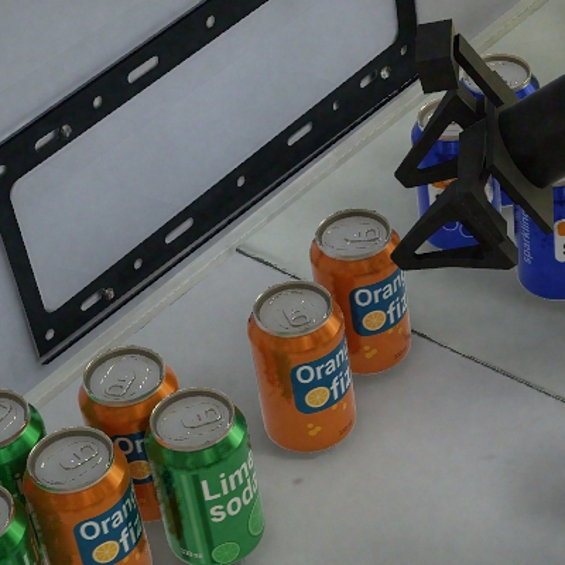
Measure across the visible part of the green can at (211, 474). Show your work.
True size ≈ 6.6 cm
Edges: (154, 487), (255, 466)
Apparent size = √((255 - 154)² + (487 - 466)²) = 103 px
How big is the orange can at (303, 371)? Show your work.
True size ≈ 12.1 cm
Edges: (287, 281), (318, 450)
Apparent size = √((318 - 287)² + (450 - 281)²) = 172 px
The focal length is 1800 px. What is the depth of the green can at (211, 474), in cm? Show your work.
Depth = focal length × true size / apparent size = 1800 × 6.6 / 103 = 115.3 cm
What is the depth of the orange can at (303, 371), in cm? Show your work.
Depth = focal length × true size / apparent size = 1800 × 12.1 / 172 = 126.6 cm
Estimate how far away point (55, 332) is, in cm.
137.3
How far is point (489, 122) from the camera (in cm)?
113.1
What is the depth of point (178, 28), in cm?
136.1
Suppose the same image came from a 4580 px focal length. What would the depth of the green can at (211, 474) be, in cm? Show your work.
Depth = focal length × true size / apparent size = 4580 × 6.6 / 103 = 293.5 cm
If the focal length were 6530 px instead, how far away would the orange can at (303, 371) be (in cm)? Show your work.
Depth = focal length × true size / apparent size = 6530 × 12.1 / 172 = 459.4 cm
